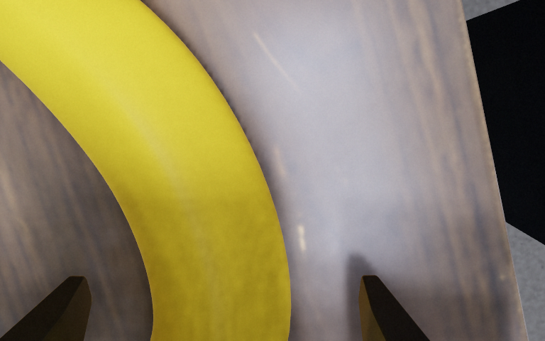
Along the camera's viewing axis, pixel x=86, y=77 is 11.2 centimeters out.
Pixel x=161, y=42 is at a depth of 11.9 centimeters.
The straight-line distance between pixel x=194, y=323 and pixel x=86, y=77 is 6.2 centimeters.
The distance of pixel x=494, y=279 from pixel x=436, y=260 is about 1.9 centimeters.
In the real scene, pixel x=161, y=42 and pixel x=283, y=279 are separated by 6.5 centimeters, point to point.
The distance from the camera to pixel x=194, y=323 is 12.1 centimeters.
Looking through the camera, pixel x=494, y=279 is about 15.5 centimeters away.
Looking at pixel x=107, y=196 and pixel x=283, y=279, what sits nearer the lens is pixel x=283, y=279.
